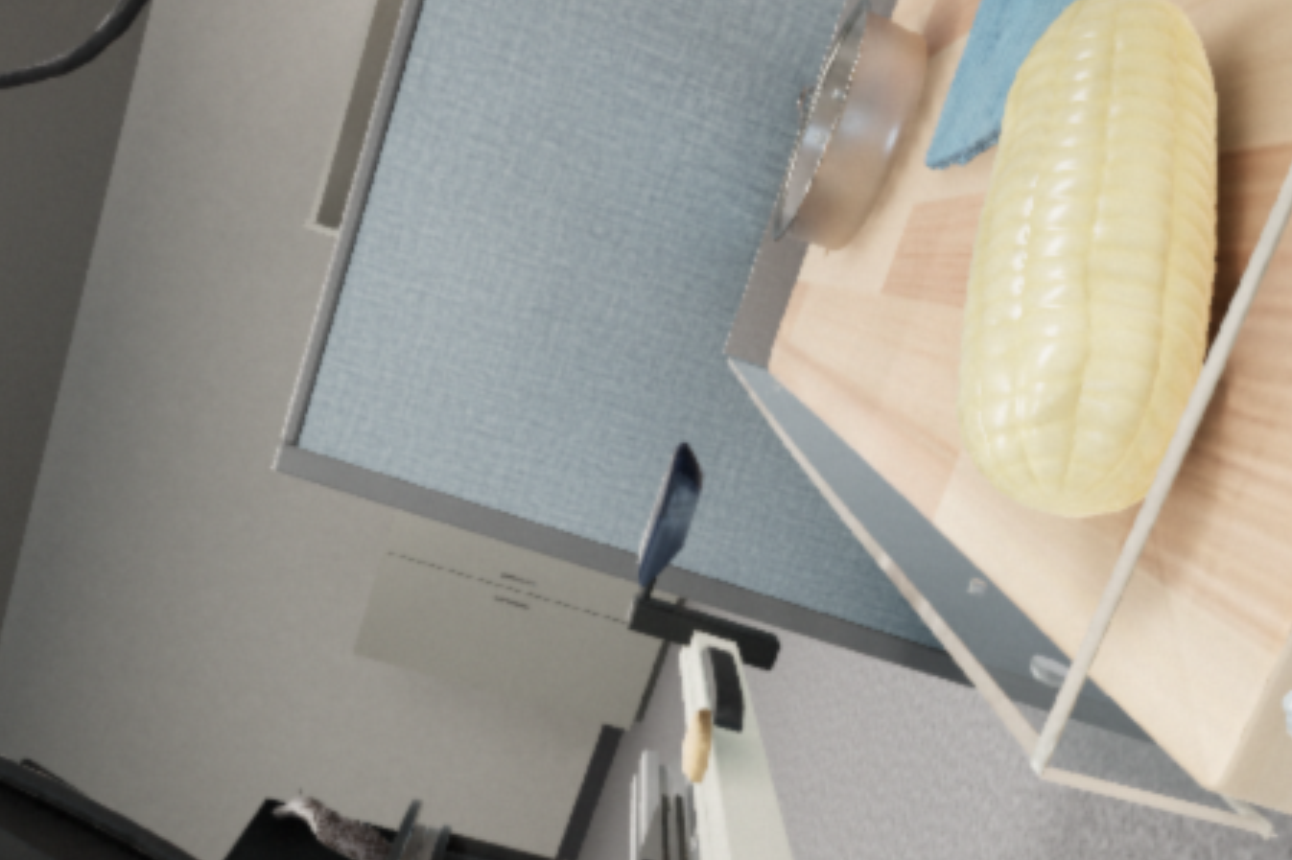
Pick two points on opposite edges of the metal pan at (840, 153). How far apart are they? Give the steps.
True size ≈ 8.7 cm
Edge pixels: (810, 244), (886, 19)
Size in pixels = sqrt((886 - 810)^2 + (244 - 19)^2) = 237 px
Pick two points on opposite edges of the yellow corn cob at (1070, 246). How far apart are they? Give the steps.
True size ≈ 3.1 cm
Edge pixels: (976, 235), (1214, 263)
Size in pixels = sqrt((1214 - 976)^2 + (263 - 235)^2) = 240 px
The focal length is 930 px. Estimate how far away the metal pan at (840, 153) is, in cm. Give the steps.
Depth = focal length * true size / size in pixels = 930 * 8.7 / 237 = 34.1 cm
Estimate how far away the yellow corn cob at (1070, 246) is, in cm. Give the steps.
Depth = focal length * true size / size in pixels = 930 * 3.1 / 240 = 12.0 cm
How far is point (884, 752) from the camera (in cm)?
149.4
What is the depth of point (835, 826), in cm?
158.6
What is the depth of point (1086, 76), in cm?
13.1
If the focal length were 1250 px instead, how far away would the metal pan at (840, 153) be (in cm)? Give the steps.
Depth = focal length * true size / size in pixels = 1250 * 8.7 / 237 = 45.9 cm
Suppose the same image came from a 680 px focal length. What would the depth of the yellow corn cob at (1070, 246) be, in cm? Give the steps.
Depth = focal length * true size / size in pixels = 680 * 3.1 / 240 = 8.8 cm
